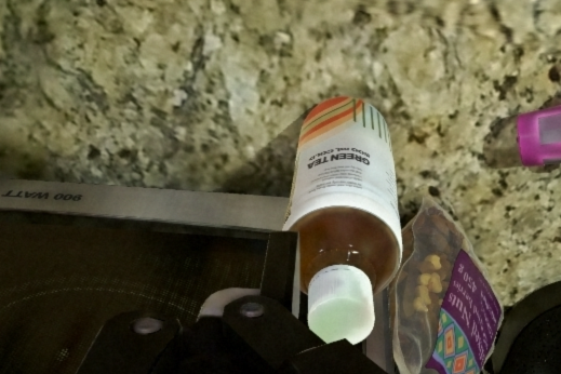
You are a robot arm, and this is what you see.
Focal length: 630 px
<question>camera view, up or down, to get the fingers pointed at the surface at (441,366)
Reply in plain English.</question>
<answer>Needs to go down.</answer>
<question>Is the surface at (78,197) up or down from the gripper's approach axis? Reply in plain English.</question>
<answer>Shift down.</answer>
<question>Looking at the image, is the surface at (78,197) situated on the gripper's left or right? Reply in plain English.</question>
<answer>Going by the photo, left.</answer>
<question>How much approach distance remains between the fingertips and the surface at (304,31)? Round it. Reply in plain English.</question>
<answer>Something like 11 inches.</answer>
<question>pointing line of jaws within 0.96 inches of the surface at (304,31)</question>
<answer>No.</answer>
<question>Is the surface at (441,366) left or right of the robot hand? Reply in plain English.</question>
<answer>The answer is right.</answer>
